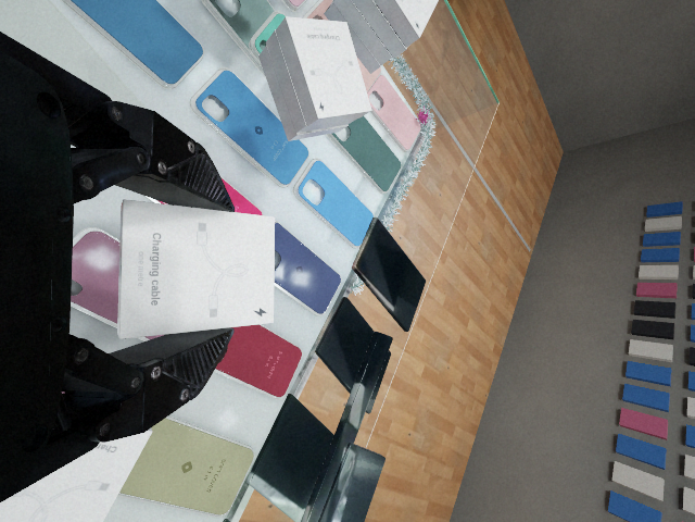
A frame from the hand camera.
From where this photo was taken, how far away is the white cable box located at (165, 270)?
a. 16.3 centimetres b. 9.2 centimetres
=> a.
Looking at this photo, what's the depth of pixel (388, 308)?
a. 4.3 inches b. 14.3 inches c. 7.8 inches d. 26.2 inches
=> b.
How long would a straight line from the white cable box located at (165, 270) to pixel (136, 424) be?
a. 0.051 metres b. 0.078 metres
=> b.
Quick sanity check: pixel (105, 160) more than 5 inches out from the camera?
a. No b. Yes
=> a.
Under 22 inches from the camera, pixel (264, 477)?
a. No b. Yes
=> b.
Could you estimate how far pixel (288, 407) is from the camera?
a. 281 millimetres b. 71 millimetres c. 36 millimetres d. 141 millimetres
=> a.
